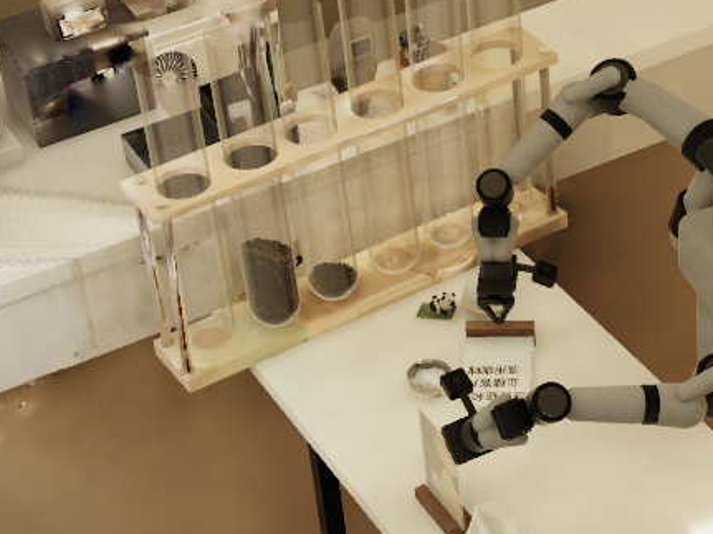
[request] Find the depth of the poster near (439, 476).
[A] 206 centimetres
[B] 390 centimetres
[C] 738 centimetres
[reply] [B] 390 centimetres
[request] Checking: how far is the point at (121, 61) from my camera right now?
[A] 689 centimetres
[B] 456 centimetres
[reply] [B] 456 centimetres
[request] What depth does the camera see the wooden rack near (296, 143) at?
[A] 419 centimetres
[B] 642 centimetres
[reply] [A] 419 centimetres
